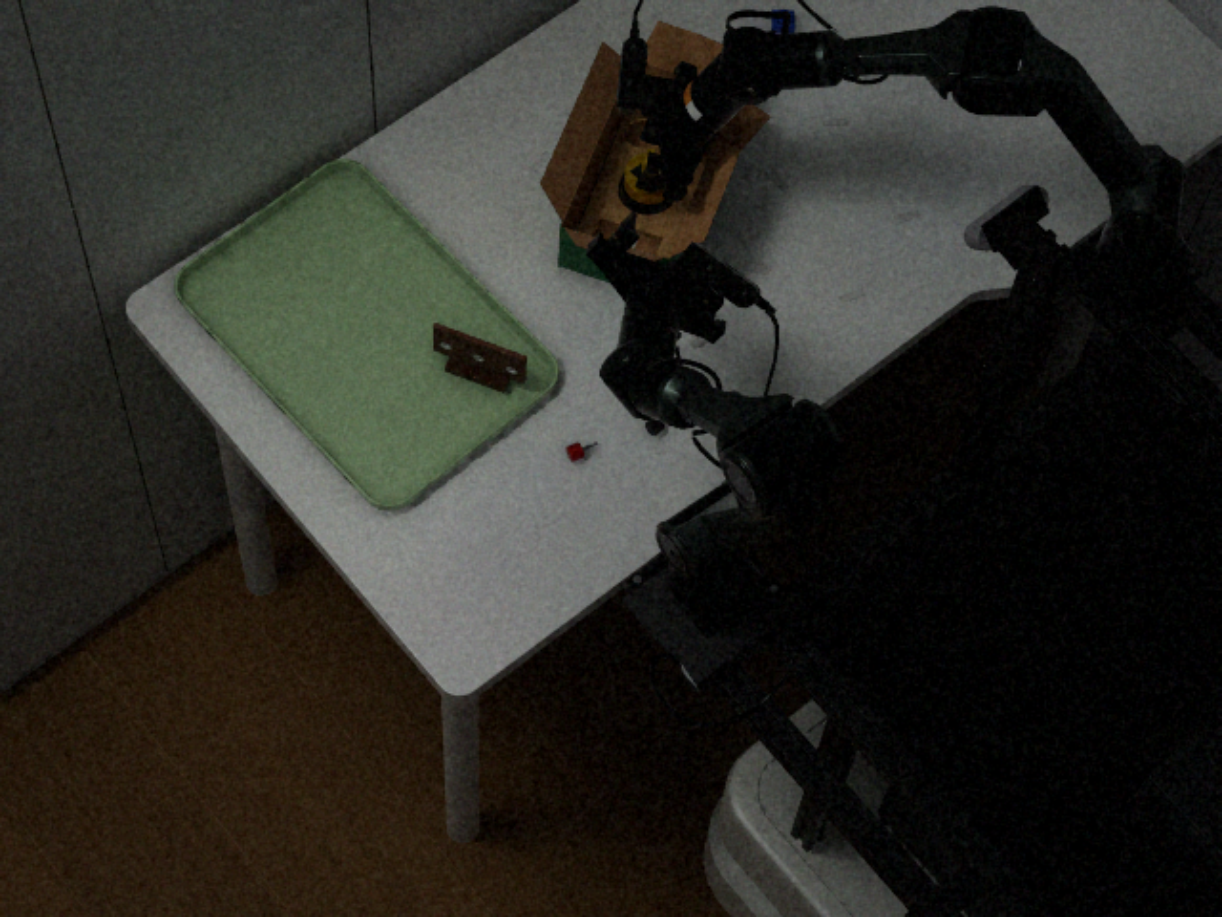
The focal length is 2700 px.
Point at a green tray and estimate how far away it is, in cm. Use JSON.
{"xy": [338, 287], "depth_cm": 296.9}
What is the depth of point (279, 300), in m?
2.958
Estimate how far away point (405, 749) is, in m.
3.530
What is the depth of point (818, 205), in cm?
304.4
